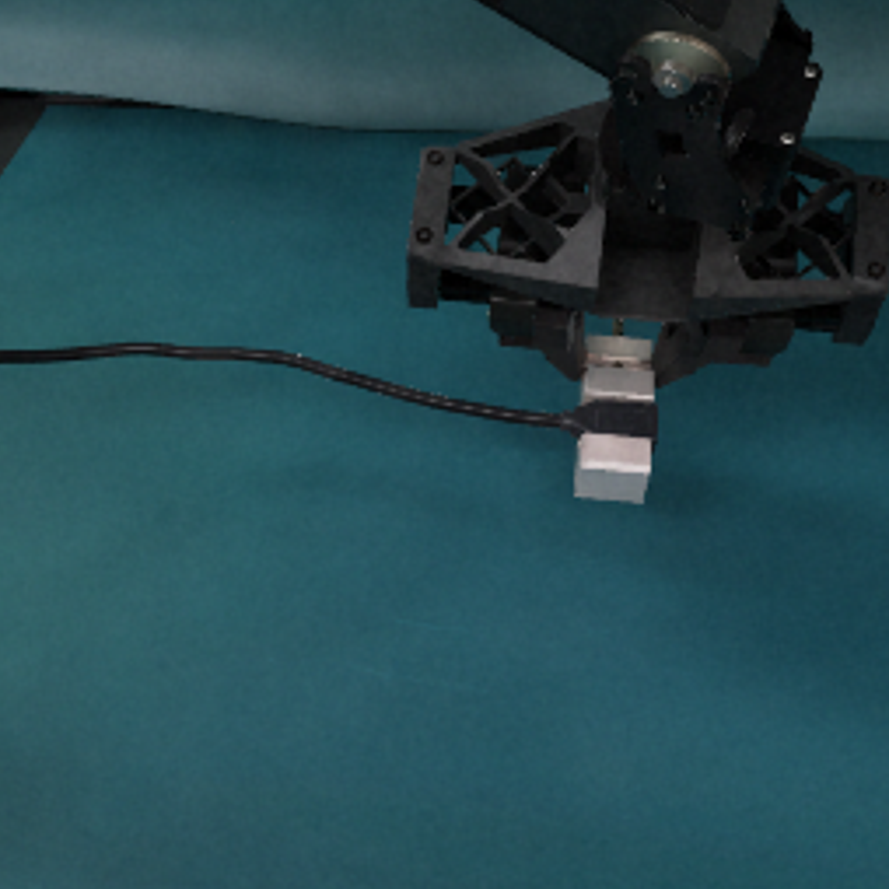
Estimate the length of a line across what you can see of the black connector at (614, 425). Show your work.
Actual size ≈ 3.5 cm
Edges: (560, 420), (657, 429)
Size in pixels = √((657 - 560)² + (429 - 420)²) = 97 px
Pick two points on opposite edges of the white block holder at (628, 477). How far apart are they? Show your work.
Actual size ≈ 2.6 cm
Edges: (578, 464), (650, 471)
Size in pixels = √((650 - 578)² + (471 - 464)²) = 72 px
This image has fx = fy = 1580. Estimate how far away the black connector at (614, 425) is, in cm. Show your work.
Depth = focal length · actual size / size in pixels = 1580 · 3.5 / 97 = 57.0 cm
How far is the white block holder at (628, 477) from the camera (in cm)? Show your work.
Depth = focal length · actual size / size in pixels = 1580 · 2.6 / 72 = 57.1 cm
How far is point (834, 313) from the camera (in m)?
0.513
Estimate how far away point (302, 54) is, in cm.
84.1
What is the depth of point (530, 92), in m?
0.816
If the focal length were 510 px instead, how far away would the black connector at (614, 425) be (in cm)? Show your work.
Depth = focal length · actual size / size in pixels = 510 · 3.5 / 97 = 18.4 cm
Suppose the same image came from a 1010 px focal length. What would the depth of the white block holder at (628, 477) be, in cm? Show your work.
Depth = focal length · actual size / size in pixels = 1010 · 2.6 / 72 = 36.5 cm
